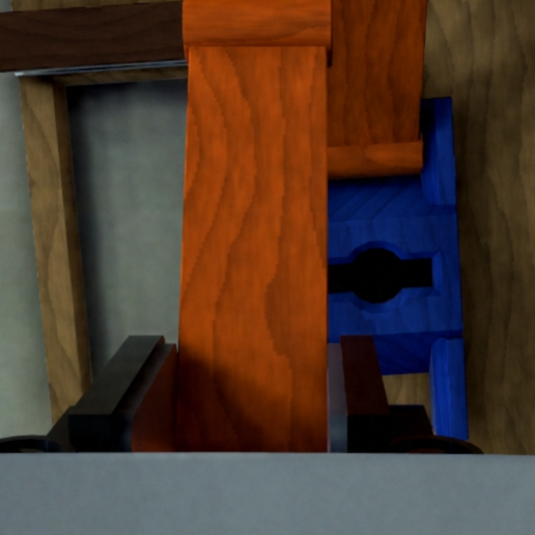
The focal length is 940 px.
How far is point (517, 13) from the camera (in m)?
0.25
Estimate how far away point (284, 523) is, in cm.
6.5
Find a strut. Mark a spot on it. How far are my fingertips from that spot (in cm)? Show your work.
Where the fingertips would meet: pixel (253, 426), depth ≈ 15.1 cm
Strut: pixel (256, 101), depth ≈ 16.1 cm
Forward = object depth - fingertip depth = 16.1 - 15.1 = 1.0 cm
Right of the fingertips ≈ 0.0 cm
Down from the fingertips ≈ -5.4 cm
Total distance = √(forward² + right² + down²) = √(1.0² + 0.0² + (-5.4)²) = 5.5 cm
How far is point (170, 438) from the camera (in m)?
0.14
